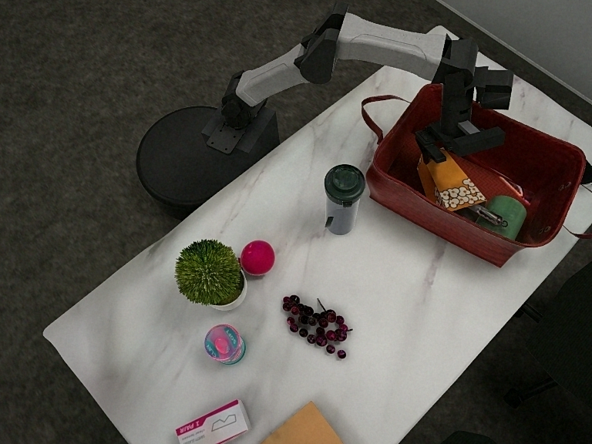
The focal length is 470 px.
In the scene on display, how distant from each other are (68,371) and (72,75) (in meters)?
1.36

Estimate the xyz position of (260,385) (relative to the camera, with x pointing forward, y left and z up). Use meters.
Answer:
(0.946, 0.072, -0.327)

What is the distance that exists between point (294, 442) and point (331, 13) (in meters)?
0.78

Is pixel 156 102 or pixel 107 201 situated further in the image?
pixel 156 102

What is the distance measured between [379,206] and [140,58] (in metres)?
1.66

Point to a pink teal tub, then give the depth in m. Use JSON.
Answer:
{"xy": [224, 339], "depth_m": 0.896}

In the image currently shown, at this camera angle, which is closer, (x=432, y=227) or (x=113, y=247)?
(x=432, y=227)

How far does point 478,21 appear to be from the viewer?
2.15 metres

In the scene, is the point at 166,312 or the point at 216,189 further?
the point at 216,189

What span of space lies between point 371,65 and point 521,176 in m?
1.28

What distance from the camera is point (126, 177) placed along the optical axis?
6.517 ft

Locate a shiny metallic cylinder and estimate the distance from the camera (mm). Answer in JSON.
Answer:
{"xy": [499, 221], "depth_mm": 950}

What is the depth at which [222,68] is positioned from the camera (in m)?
2.20

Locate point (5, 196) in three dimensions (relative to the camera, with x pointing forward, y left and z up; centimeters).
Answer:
(197.4, 121.7, 10.5)

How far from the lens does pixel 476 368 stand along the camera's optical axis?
162.4 cm

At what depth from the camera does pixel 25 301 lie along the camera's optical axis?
1789mm

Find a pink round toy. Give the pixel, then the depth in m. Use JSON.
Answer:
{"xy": [260, 251], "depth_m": 0.983}

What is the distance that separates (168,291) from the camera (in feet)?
3.38

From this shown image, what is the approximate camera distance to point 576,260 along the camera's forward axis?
1.76 meters

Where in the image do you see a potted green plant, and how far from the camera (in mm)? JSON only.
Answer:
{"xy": [213, 260], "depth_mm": 836}

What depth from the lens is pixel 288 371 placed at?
0.95m
